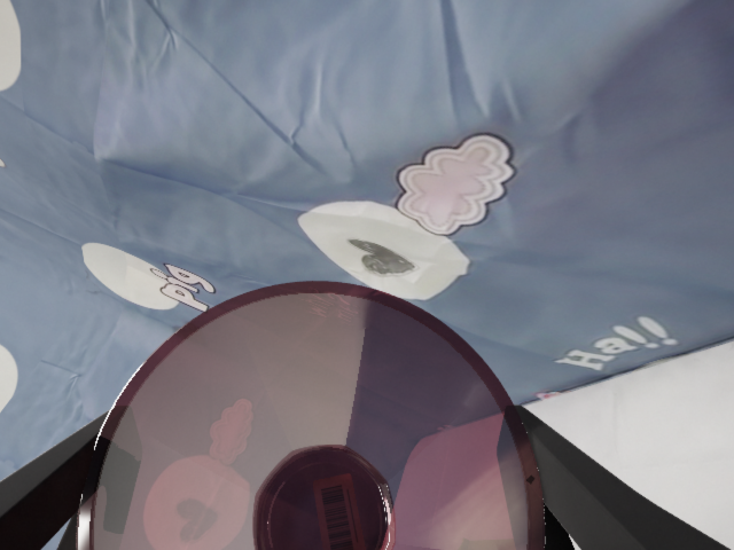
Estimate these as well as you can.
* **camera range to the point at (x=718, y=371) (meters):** 0.372
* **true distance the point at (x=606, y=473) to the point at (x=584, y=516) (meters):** 0.008
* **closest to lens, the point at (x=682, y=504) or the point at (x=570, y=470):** point at (x=570, y=470)
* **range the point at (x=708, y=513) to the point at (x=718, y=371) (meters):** 0.099
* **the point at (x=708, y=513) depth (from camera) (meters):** 0.328
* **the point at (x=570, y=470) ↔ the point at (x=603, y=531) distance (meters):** 0.010
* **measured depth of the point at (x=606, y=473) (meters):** 0.077
